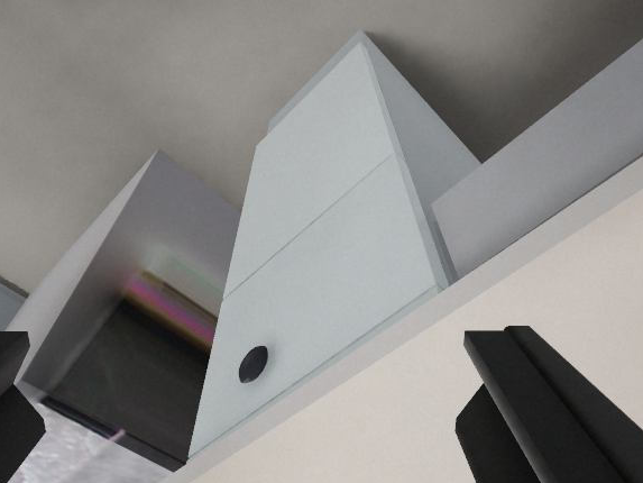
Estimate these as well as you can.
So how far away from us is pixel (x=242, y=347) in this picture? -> 422 millimeters
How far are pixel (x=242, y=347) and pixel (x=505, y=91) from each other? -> 747 millimeters
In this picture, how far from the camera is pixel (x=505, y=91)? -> 950 millimeters
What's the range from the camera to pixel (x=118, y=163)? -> 1014 millimeters
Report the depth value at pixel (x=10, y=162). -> 1009 millimeters
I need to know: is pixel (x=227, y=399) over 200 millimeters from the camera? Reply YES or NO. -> YES
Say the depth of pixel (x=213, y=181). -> 1038 millimeters
